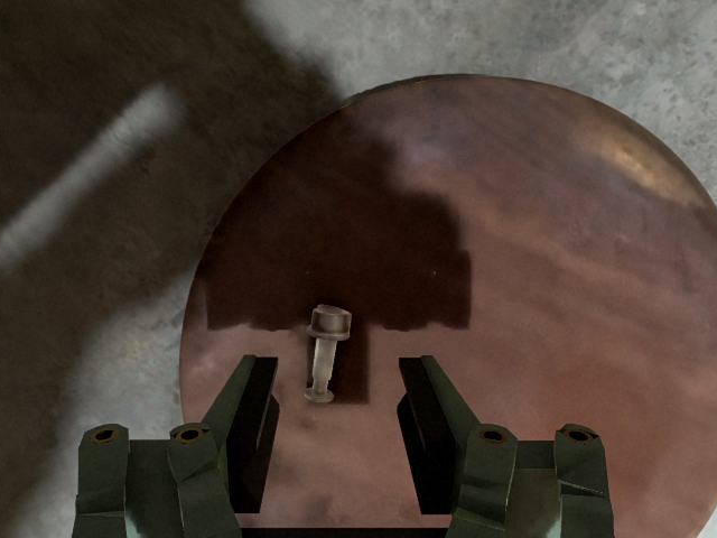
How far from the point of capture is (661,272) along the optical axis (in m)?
0.239

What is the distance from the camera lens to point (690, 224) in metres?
0.238

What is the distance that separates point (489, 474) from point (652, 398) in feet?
0.604

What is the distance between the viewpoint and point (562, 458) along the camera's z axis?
0.353ft

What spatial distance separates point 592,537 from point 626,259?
180 millimetres

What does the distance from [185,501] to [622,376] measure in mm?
220

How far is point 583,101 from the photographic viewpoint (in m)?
0.232

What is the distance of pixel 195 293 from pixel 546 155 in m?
0.177

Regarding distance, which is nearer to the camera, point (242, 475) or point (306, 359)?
point (242, 475)

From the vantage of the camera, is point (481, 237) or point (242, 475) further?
point (481, 237)

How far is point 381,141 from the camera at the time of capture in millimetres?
227

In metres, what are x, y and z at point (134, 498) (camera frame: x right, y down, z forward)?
(-0.050, 0.052, 0.107)

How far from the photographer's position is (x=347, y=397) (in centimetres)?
23.4

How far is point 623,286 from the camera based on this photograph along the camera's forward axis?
238 mm

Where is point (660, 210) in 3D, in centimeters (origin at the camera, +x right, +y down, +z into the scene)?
(14.1, -2.8, 23.7)

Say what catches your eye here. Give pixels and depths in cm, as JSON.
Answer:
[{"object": "plunger cutter", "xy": [325, 319], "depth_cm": 21.3}]

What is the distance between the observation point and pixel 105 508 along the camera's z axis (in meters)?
0.089
